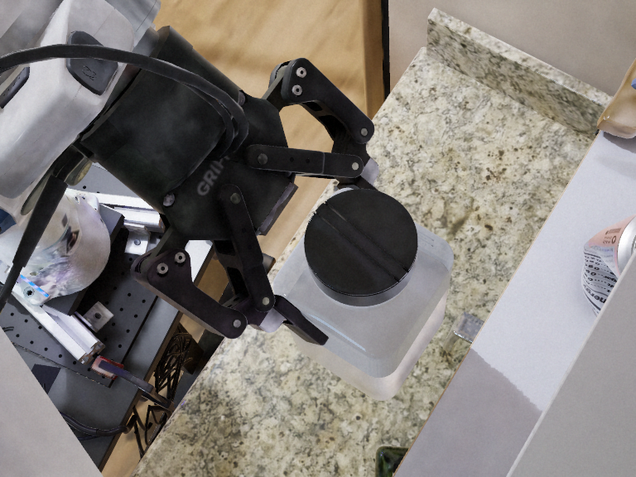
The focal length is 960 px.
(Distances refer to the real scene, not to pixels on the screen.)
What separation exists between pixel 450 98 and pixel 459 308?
32.1 centimetres

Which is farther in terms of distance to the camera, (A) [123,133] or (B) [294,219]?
(B) [294,219]

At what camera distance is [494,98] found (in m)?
1.421

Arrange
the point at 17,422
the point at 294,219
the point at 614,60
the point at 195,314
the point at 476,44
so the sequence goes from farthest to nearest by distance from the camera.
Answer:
the point at 294,219, the point at 476,44, the point at 614,60, the point at 17,422, the point at 195,314

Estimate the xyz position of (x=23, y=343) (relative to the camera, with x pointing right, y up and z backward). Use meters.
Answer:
(-0.445, -0.158, -1.456)

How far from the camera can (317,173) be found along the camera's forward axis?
0.500 metres

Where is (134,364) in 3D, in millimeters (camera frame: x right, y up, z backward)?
(-275, -189, -1443)

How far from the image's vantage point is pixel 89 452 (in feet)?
4.606

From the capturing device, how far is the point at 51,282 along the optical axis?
1.377m

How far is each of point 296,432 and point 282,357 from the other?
4.09 inches

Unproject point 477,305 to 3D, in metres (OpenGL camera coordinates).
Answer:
(0.218, -0.092, -1.318)

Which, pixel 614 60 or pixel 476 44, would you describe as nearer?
pixel 614 60

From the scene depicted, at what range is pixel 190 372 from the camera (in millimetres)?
2117

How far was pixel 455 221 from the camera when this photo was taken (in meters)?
1.362

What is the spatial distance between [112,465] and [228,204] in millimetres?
1861

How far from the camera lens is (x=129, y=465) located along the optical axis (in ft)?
7.227

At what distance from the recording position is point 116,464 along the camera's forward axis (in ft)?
7.237

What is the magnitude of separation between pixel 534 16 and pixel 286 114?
128.2 cm

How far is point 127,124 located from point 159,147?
18mm

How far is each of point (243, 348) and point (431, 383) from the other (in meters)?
0.261

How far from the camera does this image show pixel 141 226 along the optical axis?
1.461 m

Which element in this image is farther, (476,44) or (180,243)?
(476,44)

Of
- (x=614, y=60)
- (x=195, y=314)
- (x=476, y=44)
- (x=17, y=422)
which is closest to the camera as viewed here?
(x=195, y=314)
